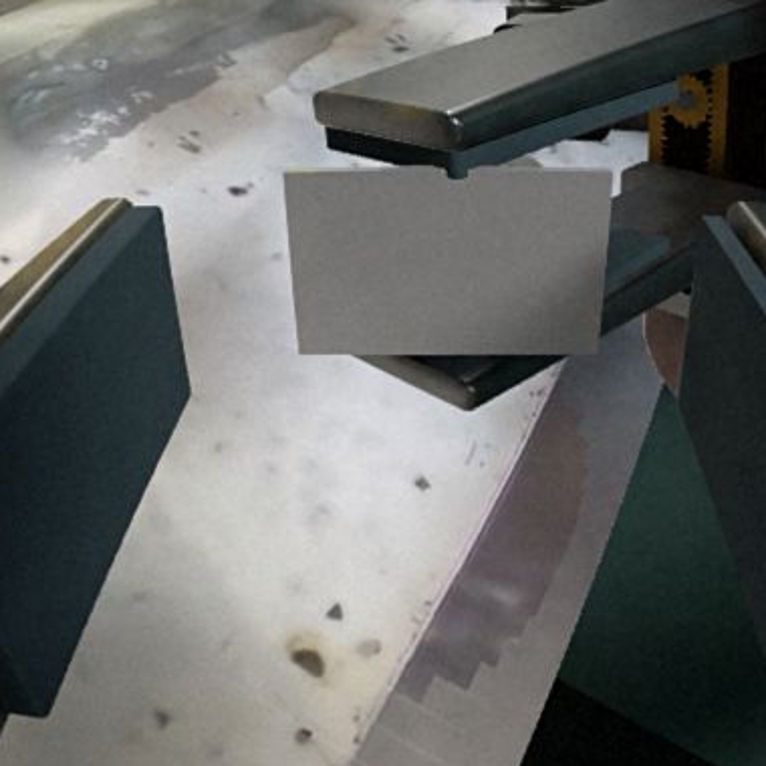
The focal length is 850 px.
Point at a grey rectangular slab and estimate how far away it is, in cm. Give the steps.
Location: (373, 275)
Edges: (290, 260), (606, 260)
Apparent size = 606 - 290 = 316 px
Physical size ≈ 3.3 cm
Distance from the camera = focal length · physical size / apparent size = 850 · 3.3 / 316 = 8.9 cm
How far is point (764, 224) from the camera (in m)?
0.072
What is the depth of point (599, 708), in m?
1.047
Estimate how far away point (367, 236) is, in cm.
8.6
